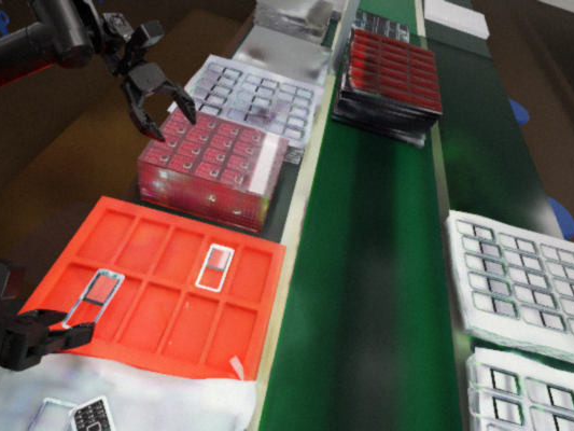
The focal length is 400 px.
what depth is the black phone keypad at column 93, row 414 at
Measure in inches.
27.0 inches
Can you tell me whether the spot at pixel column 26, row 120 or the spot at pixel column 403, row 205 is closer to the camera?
the spot at pixel column 403, row 205
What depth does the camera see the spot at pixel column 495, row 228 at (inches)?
47.4 inches
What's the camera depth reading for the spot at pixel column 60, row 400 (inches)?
27.4 inches
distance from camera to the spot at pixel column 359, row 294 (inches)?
39.5 inches
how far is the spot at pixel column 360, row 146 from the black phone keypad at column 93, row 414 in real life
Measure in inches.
44.0 inches
